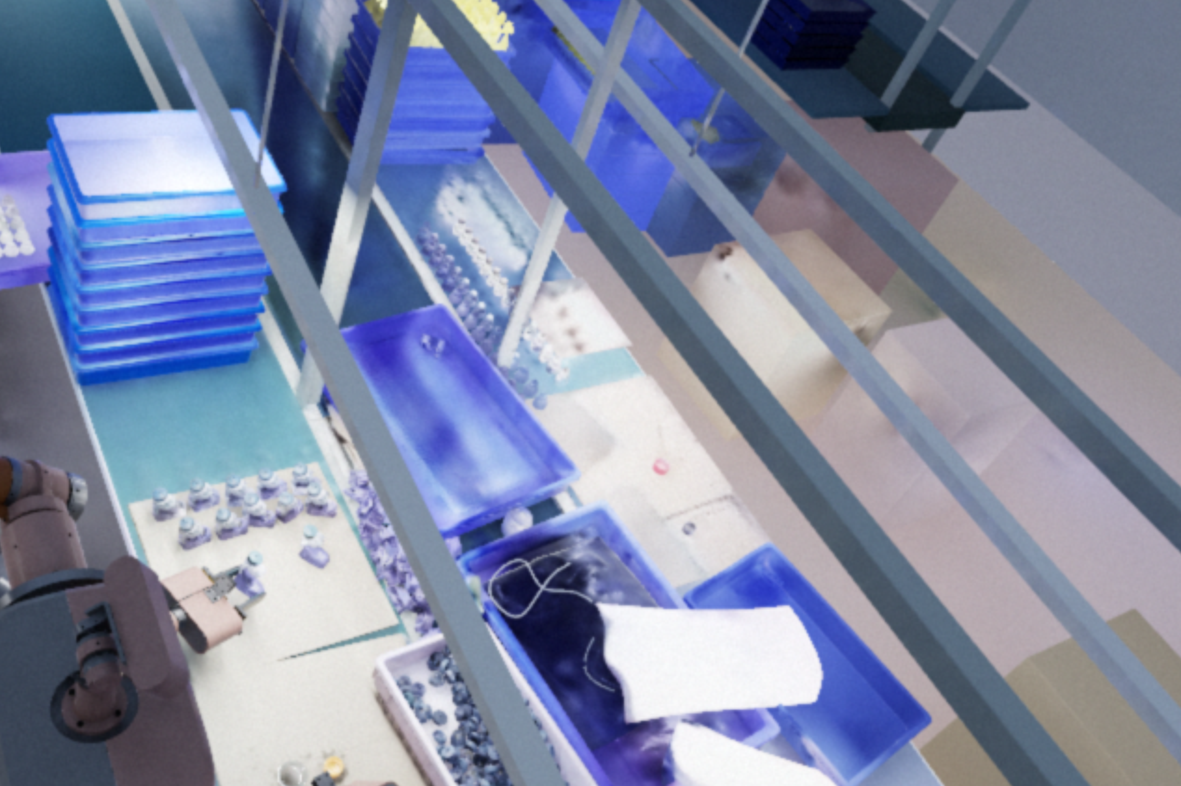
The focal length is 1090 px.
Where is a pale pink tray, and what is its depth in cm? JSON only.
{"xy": [410, 656], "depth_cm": 199.3}
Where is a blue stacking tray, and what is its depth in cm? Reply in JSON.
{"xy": [200, 321], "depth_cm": 228.7}
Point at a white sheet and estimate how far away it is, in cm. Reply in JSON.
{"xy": [652, 656], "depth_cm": 210.0}
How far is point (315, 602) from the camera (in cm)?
206.7
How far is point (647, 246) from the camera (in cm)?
134.4
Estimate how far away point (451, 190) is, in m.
3.141
